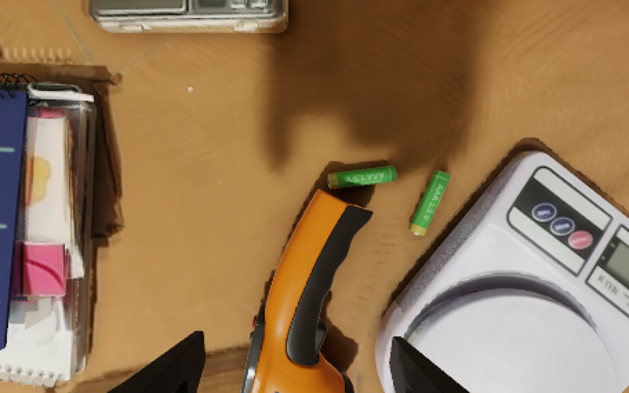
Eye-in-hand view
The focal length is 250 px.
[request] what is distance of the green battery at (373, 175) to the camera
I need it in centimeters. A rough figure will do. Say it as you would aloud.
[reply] Seventeen centimetres.
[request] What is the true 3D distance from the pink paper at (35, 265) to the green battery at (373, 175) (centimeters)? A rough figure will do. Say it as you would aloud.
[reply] Twenty-one centimetres.
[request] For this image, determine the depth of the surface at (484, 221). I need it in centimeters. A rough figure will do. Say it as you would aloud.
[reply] Sixteen centimetres.
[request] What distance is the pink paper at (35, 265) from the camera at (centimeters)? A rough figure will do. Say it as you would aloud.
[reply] Fourteen centimetres.
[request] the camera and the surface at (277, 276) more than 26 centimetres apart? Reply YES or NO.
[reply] NO.
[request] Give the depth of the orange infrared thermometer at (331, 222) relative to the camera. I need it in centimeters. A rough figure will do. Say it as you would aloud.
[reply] Fifteen centimetres.
